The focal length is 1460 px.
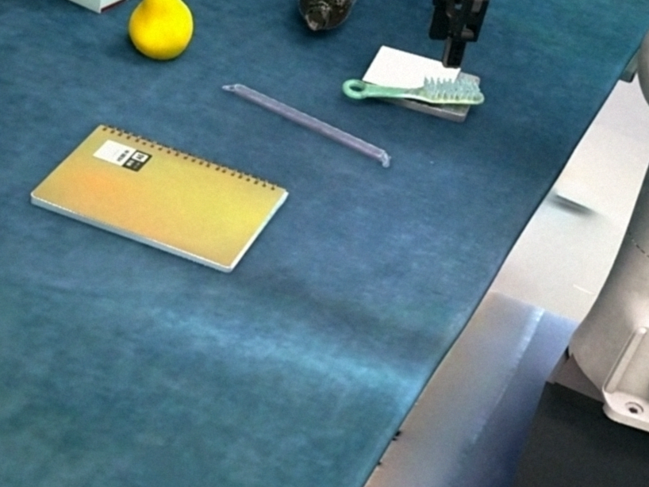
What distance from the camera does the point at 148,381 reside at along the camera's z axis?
122.0 cm

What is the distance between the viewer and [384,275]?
55.10 inches

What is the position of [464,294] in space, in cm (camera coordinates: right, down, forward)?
(13.4, 4.9, 139.5)

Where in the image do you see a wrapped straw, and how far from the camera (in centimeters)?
(277, 105), 161.5 centimeters

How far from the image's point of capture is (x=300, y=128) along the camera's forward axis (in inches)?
63.07

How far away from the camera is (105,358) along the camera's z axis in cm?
123.5

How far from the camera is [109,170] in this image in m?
1.451

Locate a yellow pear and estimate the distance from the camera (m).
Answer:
[163, 37], 1.648 m

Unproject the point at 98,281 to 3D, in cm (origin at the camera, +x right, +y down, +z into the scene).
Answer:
(-20.4, 3.4, 132.1)

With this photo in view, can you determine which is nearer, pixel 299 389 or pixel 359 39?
pixel 299 389

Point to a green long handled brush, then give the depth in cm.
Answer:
(434, 94), 166.7 cm

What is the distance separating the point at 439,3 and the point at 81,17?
16.73 inches

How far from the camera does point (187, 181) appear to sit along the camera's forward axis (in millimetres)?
1460

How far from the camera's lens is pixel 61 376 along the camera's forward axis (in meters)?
1.208

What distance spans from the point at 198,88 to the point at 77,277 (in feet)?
1.263

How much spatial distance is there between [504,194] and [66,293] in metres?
0.504

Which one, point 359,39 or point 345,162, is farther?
point 359,39

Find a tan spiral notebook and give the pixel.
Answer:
(211, 194)

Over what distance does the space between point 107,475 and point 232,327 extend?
0.719ft

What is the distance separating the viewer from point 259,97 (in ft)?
5.325

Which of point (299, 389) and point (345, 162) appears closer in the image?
point (299, 389)
